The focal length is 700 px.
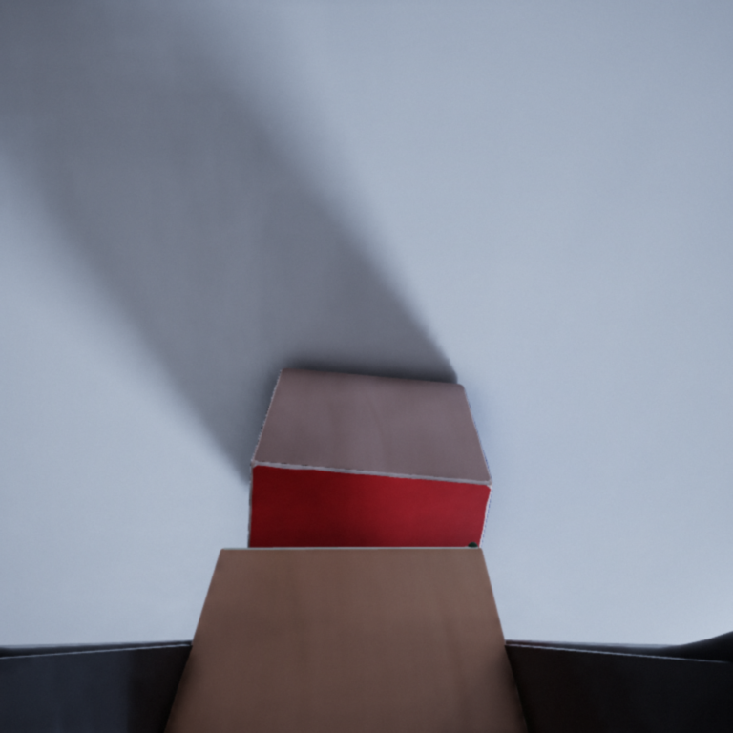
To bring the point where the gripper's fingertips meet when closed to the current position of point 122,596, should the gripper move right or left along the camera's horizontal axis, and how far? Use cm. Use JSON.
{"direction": "left", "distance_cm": 5.8}

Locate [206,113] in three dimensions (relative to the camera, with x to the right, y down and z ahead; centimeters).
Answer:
(-3.0, -4.8, 13.4)

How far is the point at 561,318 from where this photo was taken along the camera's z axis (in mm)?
148

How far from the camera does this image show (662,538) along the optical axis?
0.169 meters

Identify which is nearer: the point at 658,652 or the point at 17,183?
the point at 658,652

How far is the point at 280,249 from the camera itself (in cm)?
14.3

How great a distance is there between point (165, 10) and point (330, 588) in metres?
0.105

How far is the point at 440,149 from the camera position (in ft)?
0.445

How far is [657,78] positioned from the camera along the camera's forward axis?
131 mm

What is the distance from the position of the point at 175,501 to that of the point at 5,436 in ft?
0.134

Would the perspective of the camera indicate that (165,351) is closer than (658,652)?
No

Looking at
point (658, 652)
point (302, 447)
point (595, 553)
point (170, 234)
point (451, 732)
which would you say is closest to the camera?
point (658, 652)

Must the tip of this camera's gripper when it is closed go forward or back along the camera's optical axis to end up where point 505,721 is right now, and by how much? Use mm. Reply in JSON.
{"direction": "back", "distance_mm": 30}

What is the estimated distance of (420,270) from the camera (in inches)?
5.70

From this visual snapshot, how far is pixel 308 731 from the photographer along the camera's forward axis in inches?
2.91

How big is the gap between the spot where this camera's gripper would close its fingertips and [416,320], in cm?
7.2

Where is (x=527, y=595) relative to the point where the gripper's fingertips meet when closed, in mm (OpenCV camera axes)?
(44, 12, 70)

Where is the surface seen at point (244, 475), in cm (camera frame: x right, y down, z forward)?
(-2.8, 2.5, 16.3)

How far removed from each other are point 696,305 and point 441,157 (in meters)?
0.062

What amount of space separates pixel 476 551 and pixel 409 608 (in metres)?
0.016

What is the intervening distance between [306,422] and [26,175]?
0.244ft

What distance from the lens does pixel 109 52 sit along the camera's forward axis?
130mm

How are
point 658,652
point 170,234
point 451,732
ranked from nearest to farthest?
point 658,652 < point 451,732 < point 170,234

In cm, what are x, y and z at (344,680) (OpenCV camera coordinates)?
(-0.3, 3.6, 8.0)

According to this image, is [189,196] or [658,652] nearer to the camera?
[658,652]

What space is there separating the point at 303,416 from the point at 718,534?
10.8 centimetres

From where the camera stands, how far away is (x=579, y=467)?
6.37 inches
